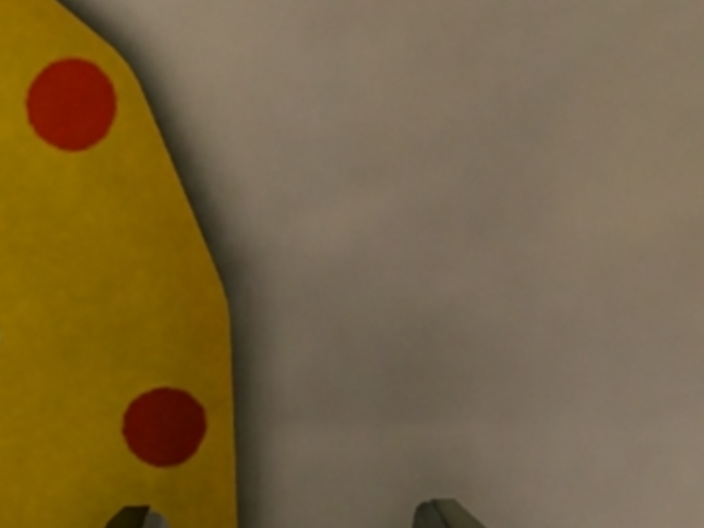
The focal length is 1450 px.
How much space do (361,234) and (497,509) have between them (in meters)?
0.05

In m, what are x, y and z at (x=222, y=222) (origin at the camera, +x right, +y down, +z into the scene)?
(-0.019, -0.006, 0.211)

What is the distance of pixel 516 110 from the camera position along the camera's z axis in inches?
8.56

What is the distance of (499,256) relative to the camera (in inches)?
8.75

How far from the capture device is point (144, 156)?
19.6 cm

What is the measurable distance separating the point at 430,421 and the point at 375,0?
2.56 inches

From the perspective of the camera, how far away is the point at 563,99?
219 millimetres

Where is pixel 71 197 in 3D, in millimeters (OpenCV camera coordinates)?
(-38, -9, 193)

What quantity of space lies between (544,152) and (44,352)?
0.08 metres

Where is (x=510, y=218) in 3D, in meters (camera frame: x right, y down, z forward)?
(0.024, -0.007, 0.221)

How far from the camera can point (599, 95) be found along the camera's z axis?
0.721 feet

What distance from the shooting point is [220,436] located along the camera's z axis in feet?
0.69

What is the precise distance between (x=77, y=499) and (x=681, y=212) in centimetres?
10.2

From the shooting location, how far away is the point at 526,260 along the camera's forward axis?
0.22 meters

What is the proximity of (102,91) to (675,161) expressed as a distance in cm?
8.9

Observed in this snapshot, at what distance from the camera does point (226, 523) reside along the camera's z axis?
0.703 ft

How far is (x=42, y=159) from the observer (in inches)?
7.53
